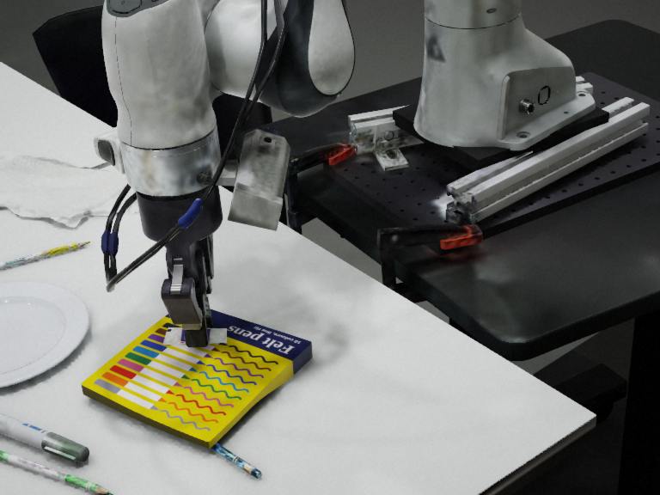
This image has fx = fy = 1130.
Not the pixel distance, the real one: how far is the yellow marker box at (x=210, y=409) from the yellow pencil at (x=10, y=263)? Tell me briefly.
roughly 38.7 cm
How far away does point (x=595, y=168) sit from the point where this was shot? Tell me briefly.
It's about 138.5 cm away.
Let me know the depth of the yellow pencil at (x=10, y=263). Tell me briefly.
I'd say 129.3 cm.
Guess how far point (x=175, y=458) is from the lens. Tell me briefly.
Point (x=175, y=458) sits about 100.4 cm away.
